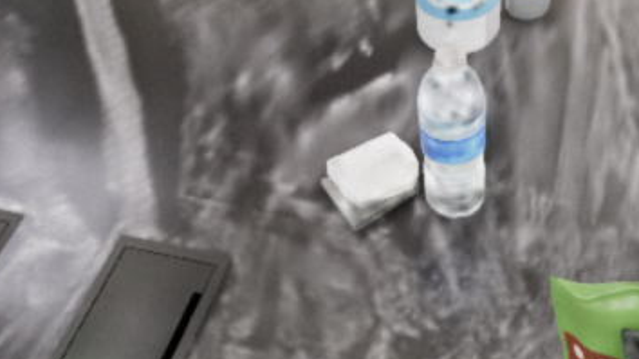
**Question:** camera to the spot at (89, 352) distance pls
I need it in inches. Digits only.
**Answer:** 33.6

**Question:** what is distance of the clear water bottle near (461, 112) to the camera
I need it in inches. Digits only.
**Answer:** 31.0

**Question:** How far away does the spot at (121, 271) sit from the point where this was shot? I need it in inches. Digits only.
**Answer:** 36.0

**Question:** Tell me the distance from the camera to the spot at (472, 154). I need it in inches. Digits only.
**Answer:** 32.9

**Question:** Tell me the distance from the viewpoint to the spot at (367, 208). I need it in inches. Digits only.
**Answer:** 36.1

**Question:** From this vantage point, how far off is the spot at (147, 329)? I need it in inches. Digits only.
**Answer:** 34.0

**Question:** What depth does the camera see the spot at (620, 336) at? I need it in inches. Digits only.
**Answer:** 24.7

